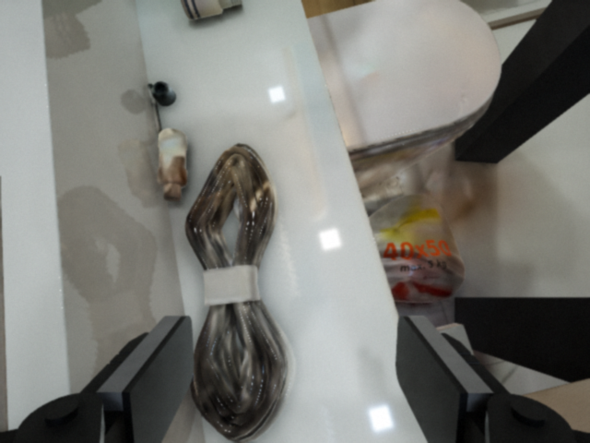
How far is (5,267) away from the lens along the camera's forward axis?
0.389 feet

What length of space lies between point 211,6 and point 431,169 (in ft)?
3.490

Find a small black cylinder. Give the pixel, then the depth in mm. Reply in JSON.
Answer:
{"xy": [167, 94], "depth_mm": 236}

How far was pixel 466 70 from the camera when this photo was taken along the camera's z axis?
74.7 centimetres

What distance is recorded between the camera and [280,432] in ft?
0.626

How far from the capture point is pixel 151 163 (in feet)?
0.714

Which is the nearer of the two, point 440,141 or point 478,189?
point 440,141

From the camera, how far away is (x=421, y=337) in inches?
3.34

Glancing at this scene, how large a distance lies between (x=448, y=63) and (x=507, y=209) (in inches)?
23.65

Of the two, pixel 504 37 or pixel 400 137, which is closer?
pixel 400 137

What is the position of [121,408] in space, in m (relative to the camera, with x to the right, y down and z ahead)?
(-0.034, 0.037, 0.065)

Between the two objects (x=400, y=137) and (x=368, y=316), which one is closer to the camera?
(x=368, y=316)

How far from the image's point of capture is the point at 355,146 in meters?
0.728

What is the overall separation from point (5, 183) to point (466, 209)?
1211 millimetres

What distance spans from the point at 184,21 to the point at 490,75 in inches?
28.83

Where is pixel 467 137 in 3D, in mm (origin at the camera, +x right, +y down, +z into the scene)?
(558, -269, 1064)

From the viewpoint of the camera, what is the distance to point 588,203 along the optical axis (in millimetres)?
1093

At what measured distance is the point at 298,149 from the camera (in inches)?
9.04

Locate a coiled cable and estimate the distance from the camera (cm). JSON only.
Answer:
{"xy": [245, 183], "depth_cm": 20.6}
